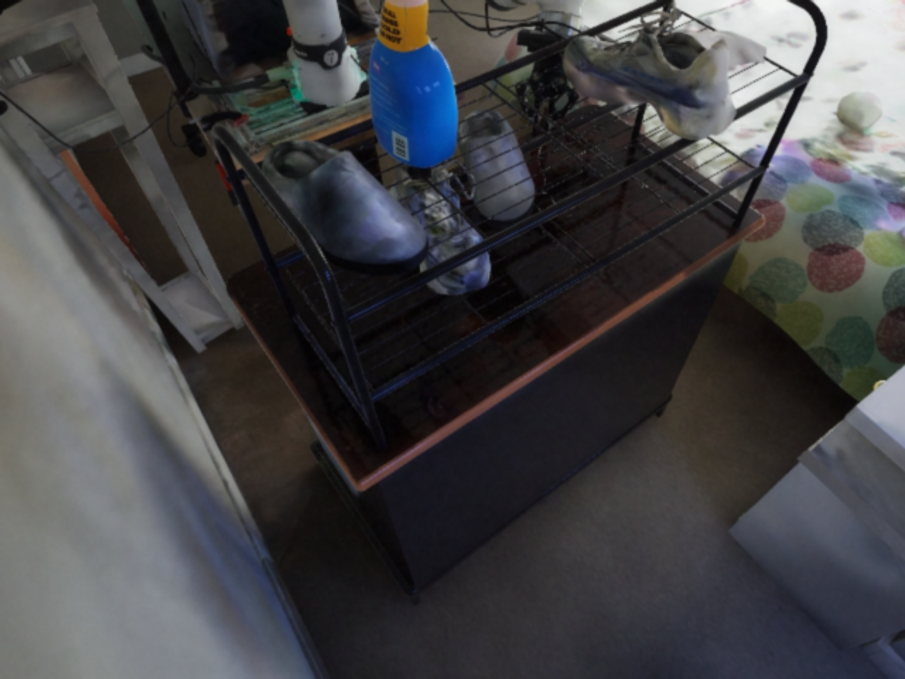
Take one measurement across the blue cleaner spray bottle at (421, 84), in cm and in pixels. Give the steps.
True span: about 10.7 cm
Edges: (369, 84), (453, 84)
Span in pixels = 453 - 369 = 84 px
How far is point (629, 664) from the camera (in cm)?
144.8
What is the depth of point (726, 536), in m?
1.623
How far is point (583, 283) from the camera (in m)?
1.101
